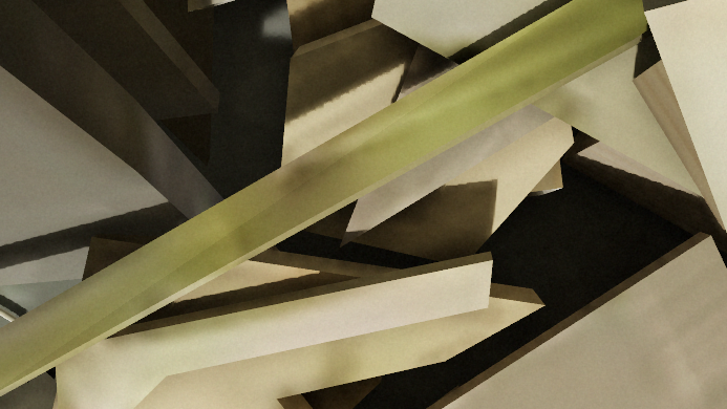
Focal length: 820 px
<question>Is the wood offcut at (133, 356) less than 200 mm out from the lens? (Y/N)</question>
<answer>Y</answer>
<question>Relative to the camera, is the surface at (508, 193) nearer than the surface at (657, 122)? (Y/N)</question>
<answer>N</answer>
<question>80 mm — is the long green strip at (357, 169) closer than that to the camera? (Y/N)</question>
<answer>N</answer>
<question>I want to know how far the surface at (458, 275) is from the camera.</question>
<answer>141 mm</answer>
<question>So how far away from us is the surface at (510, 365) in this picture?</question>
<answer>145 mm</answer>
<question>How far off is the long green strip at (357, 169) from the wood offcut at (133, 356)?</question>
<answer>55 mm</answer>
